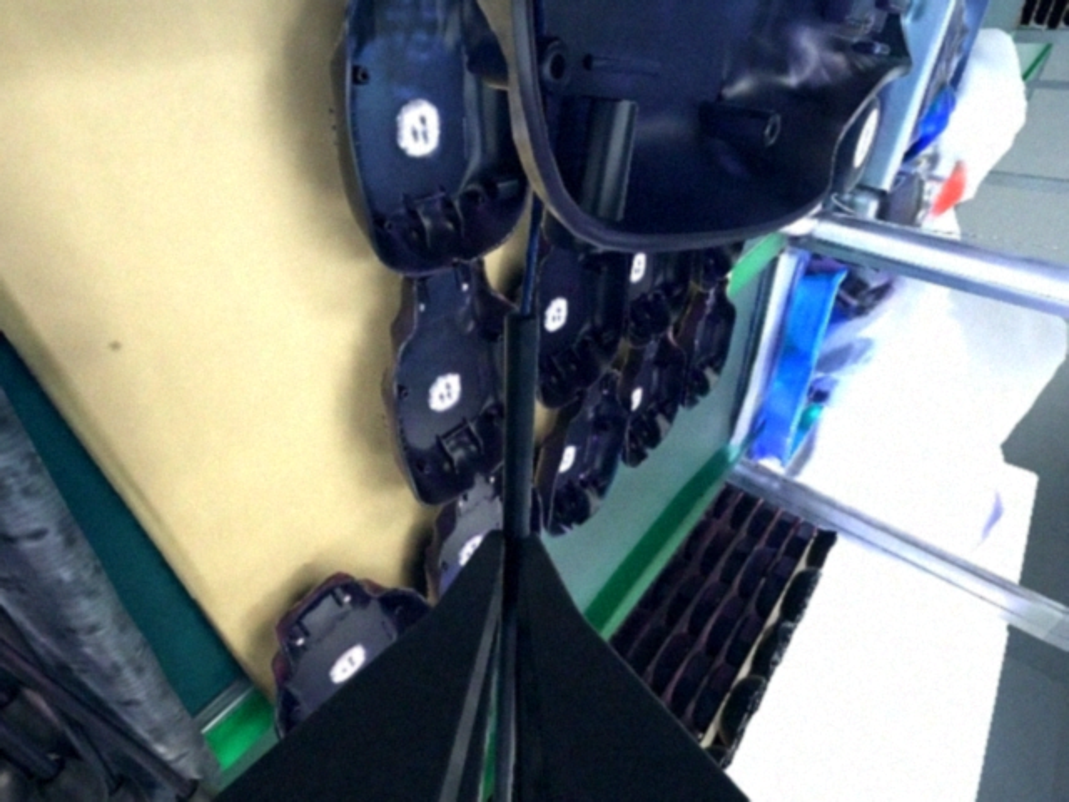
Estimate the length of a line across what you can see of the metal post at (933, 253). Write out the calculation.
Actual size ~ 5.0 cm
Edges: (926, 281), (938, 235)
Size in the image = sqrt((938 - 926)**2 + (281 - 235)**2) = 48 px
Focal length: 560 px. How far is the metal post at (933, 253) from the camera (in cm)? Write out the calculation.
Distance from the camera = focal length * actual size / size in the image = 560 * 5.0 / 48 = 58.3 cm
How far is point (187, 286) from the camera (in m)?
0.188
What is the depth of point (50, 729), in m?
0.192
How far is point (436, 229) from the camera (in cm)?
24.7
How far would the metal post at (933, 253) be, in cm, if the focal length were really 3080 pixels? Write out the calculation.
Distance from the camera = focal length * actual size / size in the image = 3080 * 5.0 / 48 = 320.8 cm
